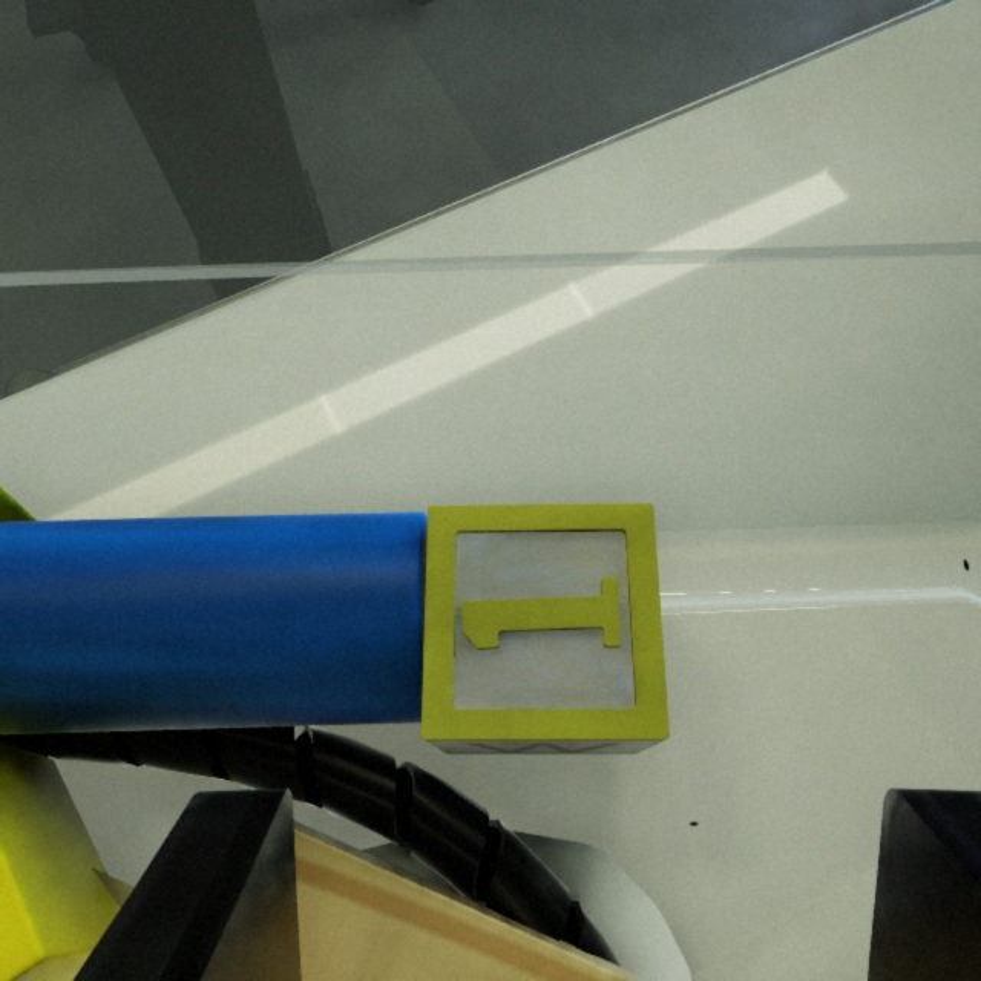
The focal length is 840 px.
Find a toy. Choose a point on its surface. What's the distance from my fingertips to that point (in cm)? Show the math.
Where the fingertips would meet: at (580, 880), depth ≈ 7.1 cm
Toy: at (521, 626), depth ≈ 10.2 cm
Ahead = object depth − fingertip depth = 10.2 − 7.1 = 3.1 cm
Right of the fingertips ≈ -0.4 cm
Down from the fingertips ≈ -1.7 cm
Total distance = √(ahead² + right² + down²) = √(3.1² + (-0.4)² + (-1.7)²) = 3.6 cm
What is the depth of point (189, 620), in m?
0.103
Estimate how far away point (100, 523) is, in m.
0.113
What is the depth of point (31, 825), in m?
0.106
